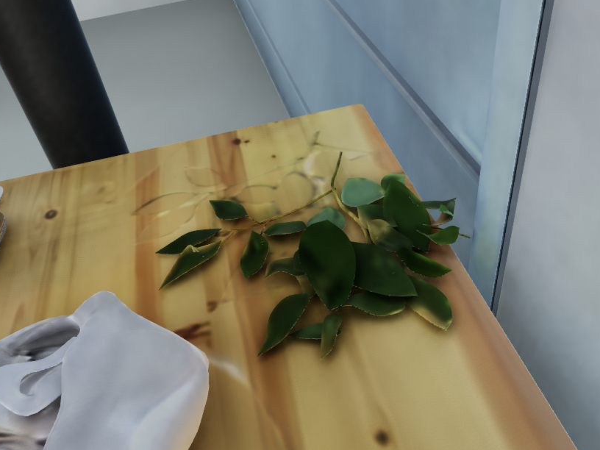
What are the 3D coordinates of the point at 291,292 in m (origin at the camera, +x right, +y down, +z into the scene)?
(-0.008, 0.066, 0.560)

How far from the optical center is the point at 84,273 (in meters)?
0.612

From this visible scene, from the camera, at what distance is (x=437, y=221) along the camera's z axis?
1.908ft

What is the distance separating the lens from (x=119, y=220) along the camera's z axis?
671 millimetres

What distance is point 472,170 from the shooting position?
0.669m

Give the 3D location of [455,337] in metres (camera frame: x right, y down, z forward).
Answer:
(0.138, 0.100, 0.500)

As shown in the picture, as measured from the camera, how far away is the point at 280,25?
5.954 ft

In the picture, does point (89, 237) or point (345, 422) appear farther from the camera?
point (89, 237)

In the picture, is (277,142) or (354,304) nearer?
(354,304)

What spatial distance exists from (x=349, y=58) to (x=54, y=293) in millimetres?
744

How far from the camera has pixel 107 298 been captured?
45.1 centimetres

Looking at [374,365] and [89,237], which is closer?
[374,365]

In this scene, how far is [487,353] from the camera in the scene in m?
0.484

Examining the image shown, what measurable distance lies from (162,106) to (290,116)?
59.4 cm

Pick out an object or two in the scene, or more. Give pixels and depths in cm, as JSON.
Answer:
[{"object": "green leafy branch", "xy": [320, 246], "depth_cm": 55.6}, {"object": "white bag", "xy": [144, 395], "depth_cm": 37.7}]

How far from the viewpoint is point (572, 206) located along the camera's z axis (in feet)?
1.450

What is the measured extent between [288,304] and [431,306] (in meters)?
0.132

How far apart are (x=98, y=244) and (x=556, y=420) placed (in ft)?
1.613
